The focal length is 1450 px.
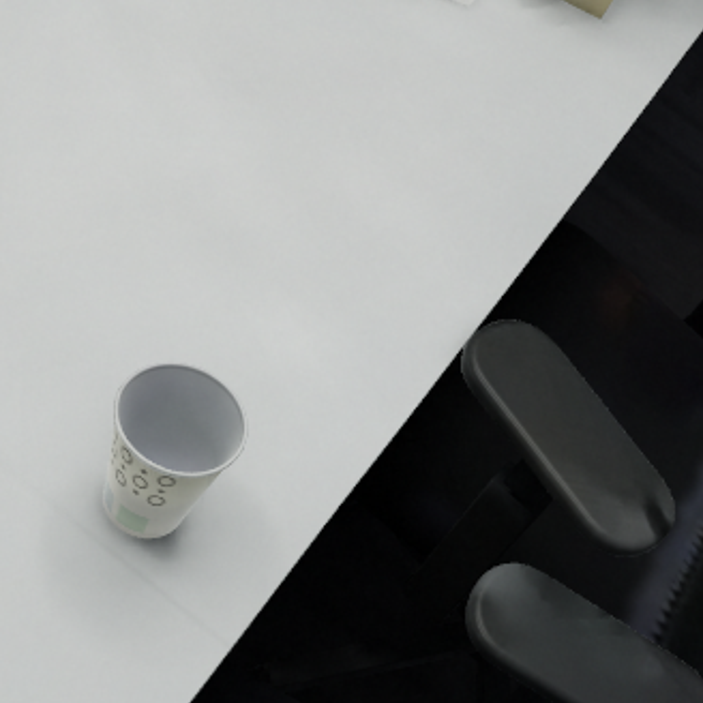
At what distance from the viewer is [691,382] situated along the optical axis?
1.578 meters

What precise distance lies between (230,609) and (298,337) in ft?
0.824

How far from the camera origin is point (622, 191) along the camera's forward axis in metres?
2.550

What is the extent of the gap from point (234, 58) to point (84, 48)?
135mm

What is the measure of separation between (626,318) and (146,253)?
64.6 cm

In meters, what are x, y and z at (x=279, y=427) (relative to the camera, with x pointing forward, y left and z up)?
(1.104, 0.054, -0.058)

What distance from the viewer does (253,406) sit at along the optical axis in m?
1.108

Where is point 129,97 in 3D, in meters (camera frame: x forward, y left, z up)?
(1.247, 0.187, 0.214)

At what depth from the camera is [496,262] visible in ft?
4.213

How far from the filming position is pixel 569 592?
1.192m

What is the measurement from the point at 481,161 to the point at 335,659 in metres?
0.673

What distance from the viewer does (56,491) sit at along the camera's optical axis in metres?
1.011

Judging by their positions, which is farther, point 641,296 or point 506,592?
point 641,296

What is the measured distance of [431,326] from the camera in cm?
121.5

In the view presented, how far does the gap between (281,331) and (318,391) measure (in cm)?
6.0

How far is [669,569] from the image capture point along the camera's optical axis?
55.83 inches

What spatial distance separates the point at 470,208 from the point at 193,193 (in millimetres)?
258

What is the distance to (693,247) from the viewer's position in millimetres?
2531

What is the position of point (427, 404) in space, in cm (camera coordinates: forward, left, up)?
(143.4, -7.6, -5.2)
